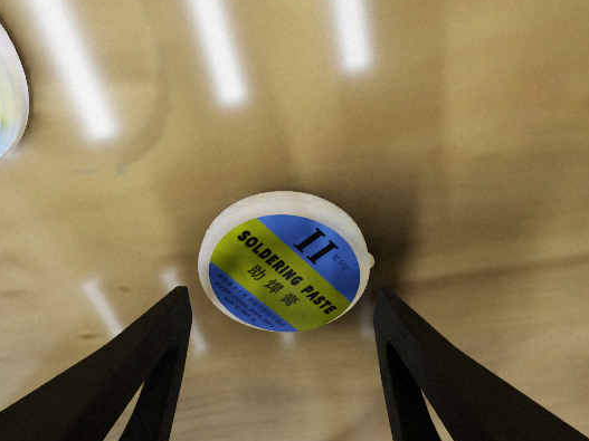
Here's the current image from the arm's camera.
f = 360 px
Q: Give the depth of the white lid at (334, 217) relative to the camera. Give it in mm. Number only.
A: 102
Q: Is pixel (437, 58) more than 200 millimeters from where the picture was taken?
A: no
Q: Work out whether pixel (568, 415) or pixel (163, 157) is the more distant one.
A: pixel (568, 415)
Q: Pixel (568, 415) from the white lid at (334, 217), distance? Give it in mm. Number only.
A: 165
Q: Please determine how far apart pixel (163, 157) and pixel (7, 36) are. Give it in mm. Number only.
A: 43
Q: How far does the camera sit from pixel (330, 287)? Give it in mm. Number only.
A: 114
Q: Let me know the depth of pixel (7, 36). Give it in mm. Number only.
A: 81
